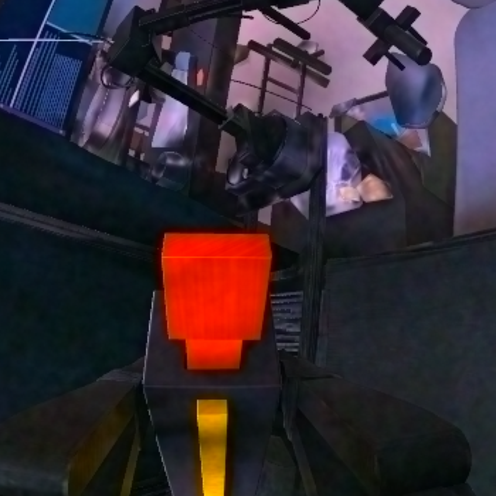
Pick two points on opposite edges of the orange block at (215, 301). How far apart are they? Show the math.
True span ≈ 2.2 cm
Opposite edges: (165, 301), (266, 301)
Apparent span = 266 - 165 = 101 px
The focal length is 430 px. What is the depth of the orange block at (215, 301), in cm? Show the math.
Depth = focal length · true span / apparent span = 430 · 2.2 / 101 = 9.4 cm
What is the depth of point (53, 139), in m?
0.734
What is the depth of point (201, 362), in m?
0.110
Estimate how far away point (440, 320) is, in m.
0.458
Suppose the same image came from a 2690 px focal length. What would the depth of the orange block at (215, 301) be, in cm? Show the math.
Depth = focal length · true span / apparent span = 2690 · 2.2 / 101 = 58.6 cm
